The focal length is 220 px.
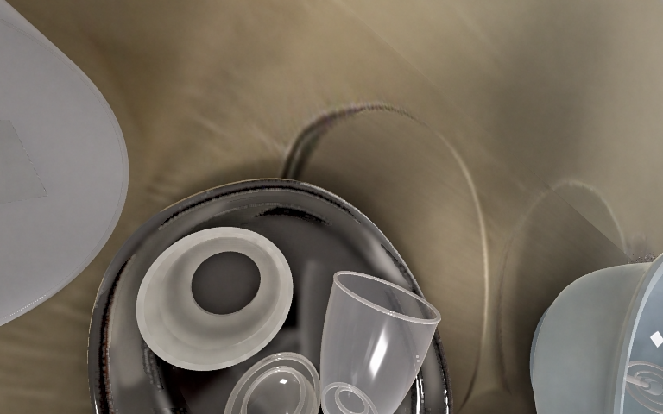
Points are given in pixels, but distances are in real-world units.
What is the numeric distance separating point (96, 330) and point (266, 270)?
5.6 centimetres

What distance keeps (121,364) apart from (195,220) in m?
0.053

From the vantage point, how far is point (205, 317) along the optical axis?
0.303 ft

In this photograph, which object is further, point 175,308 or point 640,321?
point 640,321

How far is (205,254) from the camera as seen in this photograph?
93 mm

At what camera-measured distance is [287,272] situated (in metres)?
0.089

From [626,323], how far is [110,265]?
233 mm

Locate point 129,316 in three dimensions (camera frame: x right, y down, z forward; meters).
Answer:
(-0.073, 0.039, 0.078)

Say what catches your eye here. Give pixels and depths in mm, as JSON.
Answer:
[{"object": "white collar ring", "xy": [172, 319], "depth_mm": 85}, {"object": "clear bottle cap", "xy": [385, 315], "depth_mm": 77}]

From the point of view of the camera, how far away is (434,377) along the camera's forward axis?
125 millimetres

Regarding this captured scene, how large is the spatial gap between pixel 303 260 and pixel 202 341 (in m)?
0.052

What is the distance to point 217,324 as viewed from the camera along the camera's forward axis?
9.4 cm

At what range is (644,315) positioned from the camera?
7.64 inches

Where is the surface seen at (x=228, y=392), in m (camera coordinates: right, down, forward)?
(-0.046, 0.082, 0.097)

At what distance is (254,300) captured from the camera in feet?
0.327

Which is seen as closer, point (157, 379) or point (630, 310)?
point (157, 379)

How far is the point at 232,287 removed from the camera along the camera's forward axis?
0.099 meters

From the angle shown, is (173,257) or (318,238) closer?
(173,257)
